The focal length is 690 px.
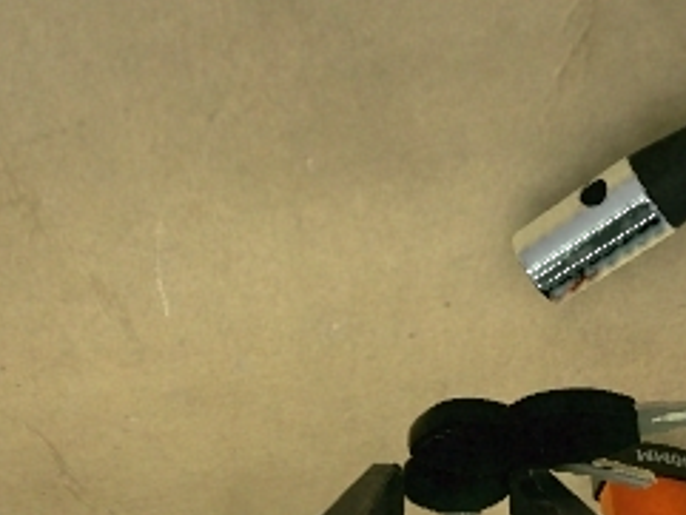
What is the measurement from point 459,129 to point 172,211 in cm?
9.3

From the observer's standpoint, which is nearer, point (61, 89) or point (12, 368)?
point (61, 89)

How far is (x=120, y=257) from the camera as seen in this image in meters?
0.243

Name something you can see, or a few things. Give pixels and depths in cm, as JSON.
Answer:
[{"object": "blue cable", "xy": [593, 217], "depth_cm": 17.8}, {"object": "black headed keys", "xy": [465, 470], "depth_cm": 13.0}]

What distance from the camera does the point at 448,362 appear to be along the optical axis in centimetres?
23.7

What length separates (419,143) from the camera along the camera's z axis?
0.666 feet

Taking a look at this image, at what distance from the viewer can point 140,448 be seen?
0.285 metres

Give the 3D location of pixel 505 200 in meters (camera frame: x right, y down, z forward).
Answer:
(0.050, -0.017, 0.205)

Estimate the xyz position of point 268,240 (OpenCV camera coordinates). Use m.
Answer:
(-0.021, -0.005, 0.229)

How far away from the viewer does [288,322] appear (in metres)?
0.243

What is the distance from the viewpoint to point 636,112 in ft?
0.606

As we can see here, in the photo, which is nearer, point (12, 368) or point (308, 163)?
point (308, 163)

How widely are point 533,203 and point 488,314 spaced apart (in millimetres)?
42

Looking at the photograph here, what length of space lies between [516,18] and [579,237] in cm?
5.9

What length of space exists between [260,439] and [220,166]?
110 mm

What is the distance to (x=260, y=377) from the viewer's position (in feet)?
0.842

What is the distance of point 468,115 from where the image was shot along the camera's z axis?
19.6 centimetres
